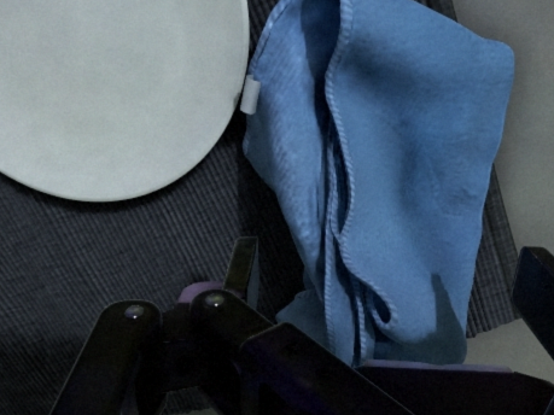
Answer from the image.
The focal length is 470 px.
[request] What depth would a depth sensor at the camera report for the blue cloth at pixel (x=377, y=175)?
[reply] Estimated at 0.178 meters.
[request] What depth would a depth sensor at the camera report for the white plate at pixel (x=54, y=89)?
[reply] Estimated at 0.193 meters.
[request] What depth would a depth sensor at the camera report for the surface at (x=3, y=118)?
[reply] Estimated at 0.198 meters.
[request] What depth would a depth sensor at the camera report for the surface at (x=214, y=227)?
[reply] Estimated at 0.219 meters.
